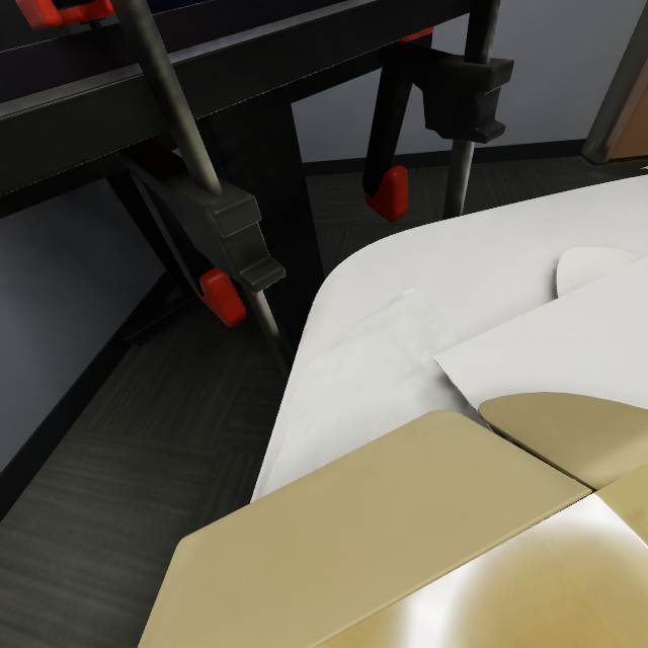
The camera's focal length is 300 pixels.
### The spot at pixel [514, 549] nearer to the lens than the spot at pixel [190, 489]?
yep

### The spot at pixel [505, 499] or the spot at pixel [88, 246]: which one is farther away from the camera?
Between the spot at pixel [505, 499] and the spot at pixel [88, 246], the greater distance from the camera belongs to the spot at pixel [88, 246].

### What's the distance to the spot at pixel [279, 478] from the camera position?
Judging by eye, the spot at pixel [279, 478] is 0.140 m from the camera.

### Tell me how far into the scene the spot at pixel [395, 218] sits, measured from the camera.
Seen from the camera, the spot at pixel [395, 218] lies at a depth of 0.339 m.

